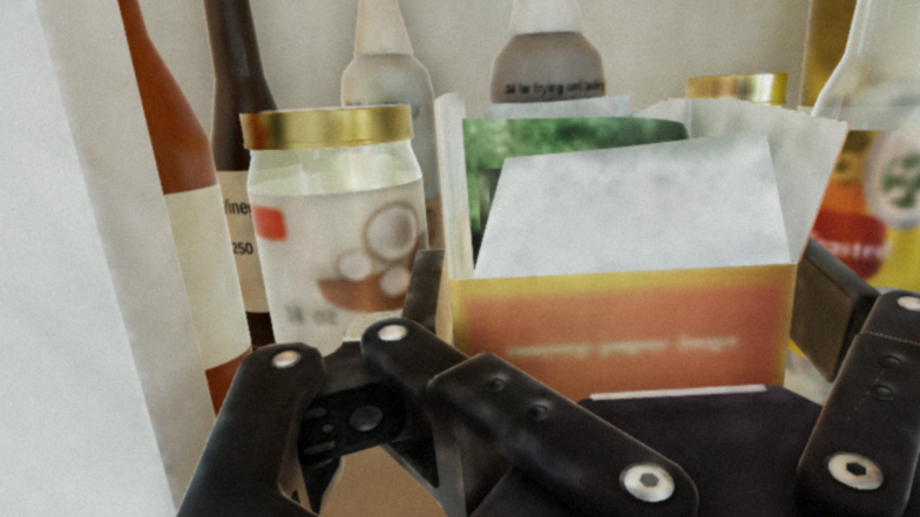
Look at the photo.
- how far from pixel column 310, row 315 are the gripper tips right now
I need it in inches.
= 6.0
- Quick one: fingertip distance to pixel column 403, row 504? I need it in inches.
= 4.6
- Report fingertip-to-pixel column 830, row 215 range. I need it in inches.
= 4.7
